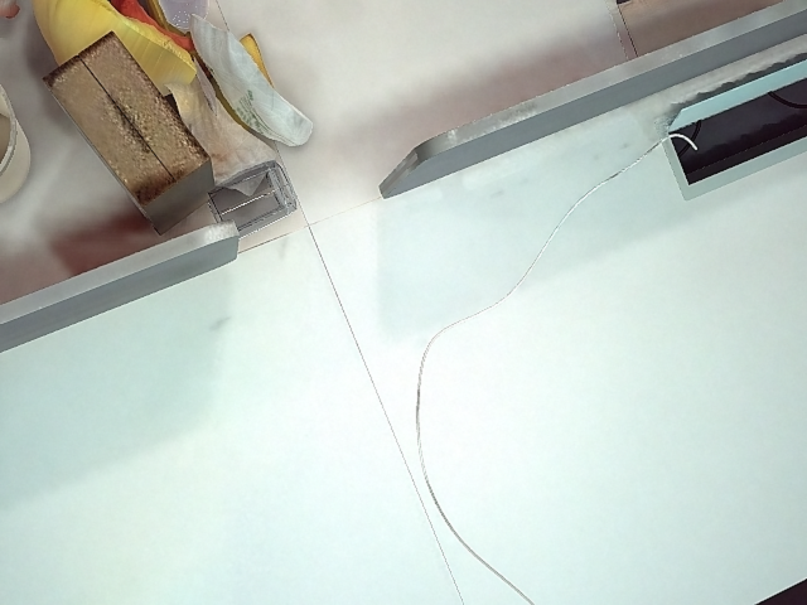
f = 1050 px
object width the carton:
0.09 metres
further back: the clear container or the carton:
the clear container
the clear container at (267, 193) distance from the white plastic bag at (232, 57):
0.17 metres
the white plastic bag at (232, 57) depth (from camera):
1.25 metres
